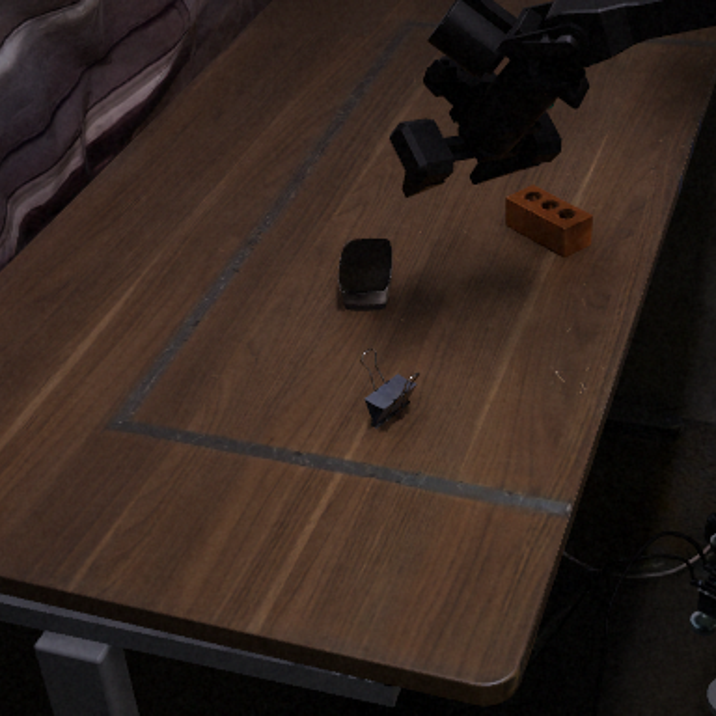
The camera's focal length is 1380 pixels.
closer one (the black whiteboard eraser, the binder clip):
The binder clip.
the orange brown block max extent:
0.1 meters.
